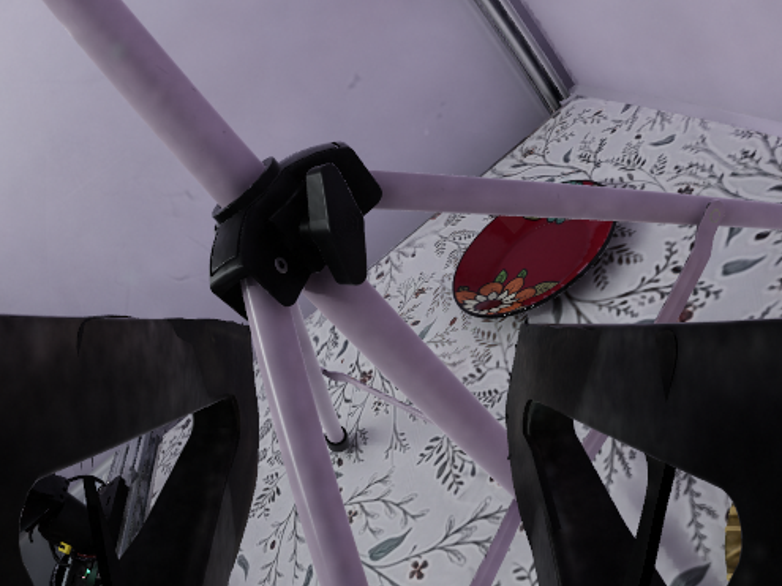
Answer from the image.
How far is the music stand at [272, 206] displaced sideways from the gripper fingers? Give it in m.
Left: 0.032 meters.
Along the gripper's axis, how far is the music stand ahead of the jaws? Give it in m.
0.084 meters.
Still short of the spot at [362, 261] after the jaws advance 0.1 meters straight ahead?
No.
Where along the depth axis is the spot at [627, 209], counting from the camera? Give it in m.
0.209 meters.
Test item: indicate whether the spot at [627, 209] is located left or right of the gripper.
Right.
